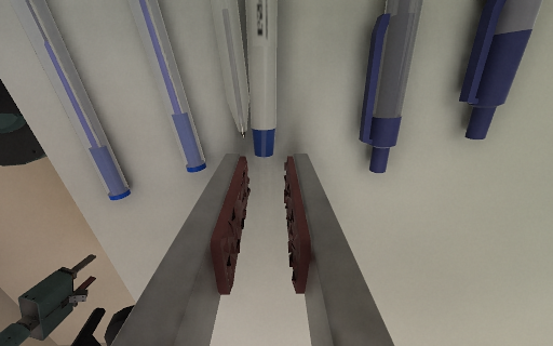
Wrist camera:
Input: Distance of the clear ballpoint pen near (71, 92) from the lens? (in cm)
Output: 6.4 centimeters
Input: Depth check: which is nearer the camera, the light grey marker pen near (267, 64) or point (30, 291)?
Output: The light grey marker pen near (267, 64)
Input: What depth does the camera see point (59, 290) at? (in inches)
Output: 19.2 inches
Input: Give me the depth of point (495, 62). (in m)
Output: 0.061 meters
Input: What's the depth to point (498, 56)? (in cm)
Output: 6.0 centimeters
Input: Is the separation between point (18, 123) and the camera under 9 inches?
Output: No
